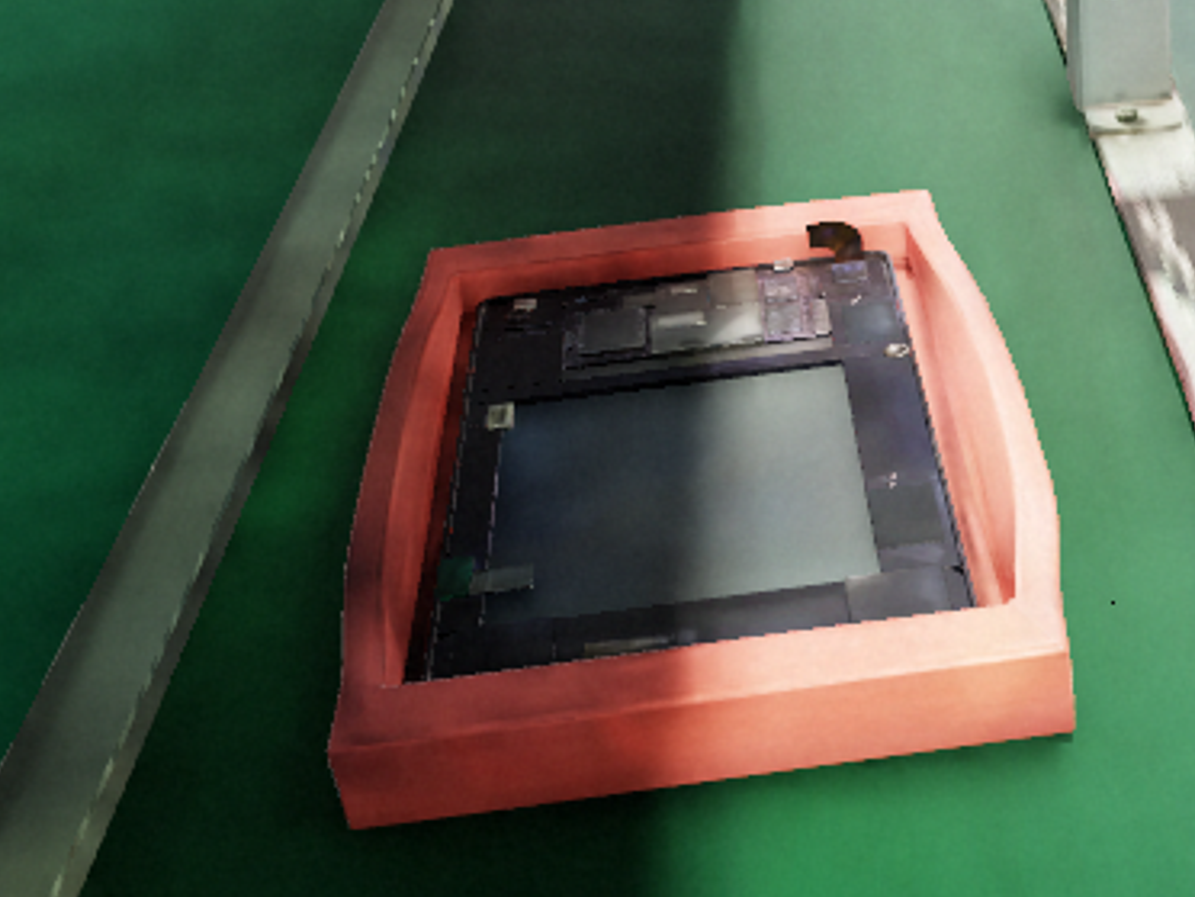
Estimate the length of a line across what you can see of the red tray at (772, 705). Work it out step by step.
True size ≈ 22.6 cm
Edges: (350, 545), (1040, 451)
Size in the image = sqrt((1040 - 350)^2 + (545 - 451)^2) = 696 px
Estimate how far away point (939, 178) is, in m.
0.948
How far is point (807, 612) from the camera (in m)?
0.628
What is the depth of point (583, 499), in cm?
70.0
